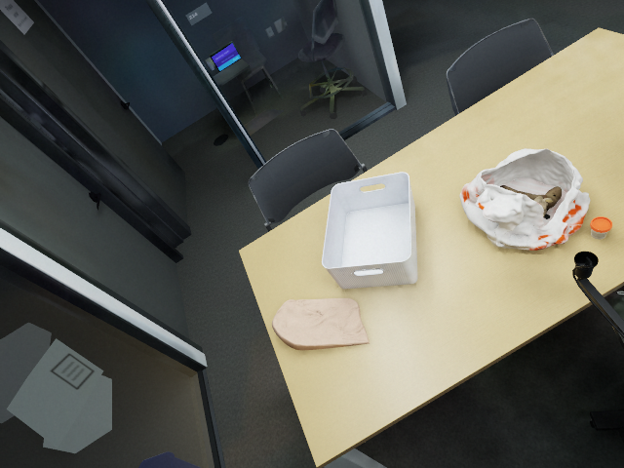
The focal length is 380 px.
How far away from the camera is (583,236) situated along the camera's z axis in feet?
3.73

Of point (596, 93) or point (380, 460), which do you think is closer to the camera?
point (596, 93)

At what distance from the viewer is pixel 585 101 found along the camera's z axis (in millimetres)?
1432

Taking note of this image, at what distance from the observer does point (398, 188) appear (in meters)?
1.42

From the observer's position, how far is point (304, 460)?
200.7 cm

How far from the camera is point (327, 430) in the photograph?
1087 mm

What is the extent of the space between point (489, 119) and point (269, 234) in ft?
3.42

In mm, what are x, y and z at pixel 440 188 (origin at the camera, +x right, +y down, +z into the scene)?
(491, -174, 1451)

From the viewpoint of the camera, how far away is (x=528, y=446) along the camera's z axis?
5.550ft

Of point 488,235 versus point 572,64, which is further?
point 572,64

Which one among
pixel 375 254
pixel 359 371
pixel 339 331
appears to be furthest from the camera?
pixel 375 254

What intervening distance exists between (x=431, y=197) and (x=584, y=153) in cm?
52.0

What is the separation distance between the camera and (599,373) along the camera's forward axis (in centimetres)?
175.0

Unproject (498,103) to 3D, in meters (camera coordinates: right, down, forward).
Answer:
(0.788, -0.550, 1.601)

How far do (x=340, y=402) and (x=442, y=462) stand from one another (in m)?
1.02

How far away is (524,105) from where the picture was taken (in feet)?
5.05

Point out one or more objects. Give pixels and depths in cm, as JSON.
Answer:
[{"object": "chair", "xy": [331, 162], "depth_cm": 174.1}, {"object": "white plastic bin", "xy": [384, 236], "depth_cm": 141.4}, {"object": "flat pinkish slab", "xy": [308, 322], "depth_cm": 128.1}]

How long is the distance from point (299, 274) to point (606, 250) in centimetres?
97.5
